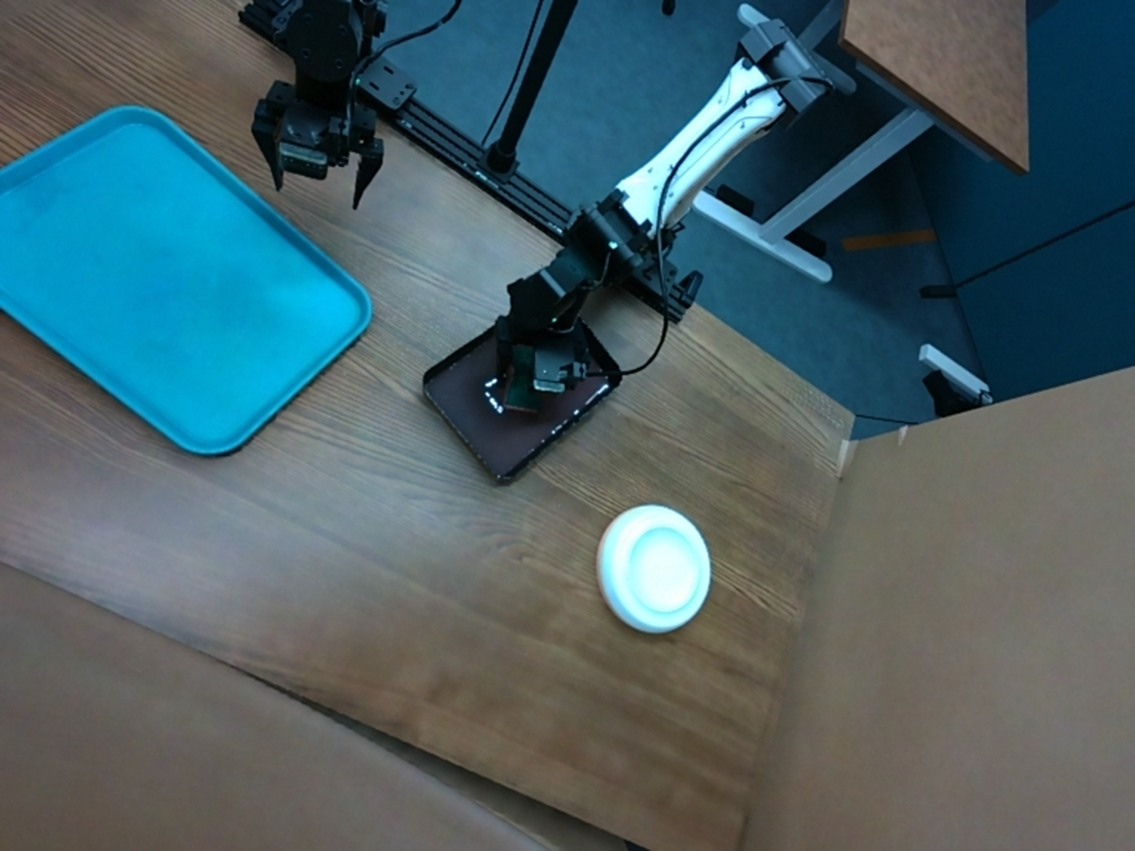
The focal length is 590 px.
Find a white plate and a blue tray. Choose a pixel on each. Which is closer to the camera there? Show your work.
White plate: at (649, 542), depth ≈ 86.2 cm
Blue tray: at (229, 279), depth ≈ 76.1 cm
Compare the depths: 76.1 < 86.2
Closer to the camera: blue tray
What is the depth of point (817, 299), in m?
2.26
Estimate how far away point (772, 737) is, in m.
0.90
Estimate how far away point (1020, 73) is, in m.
1.77
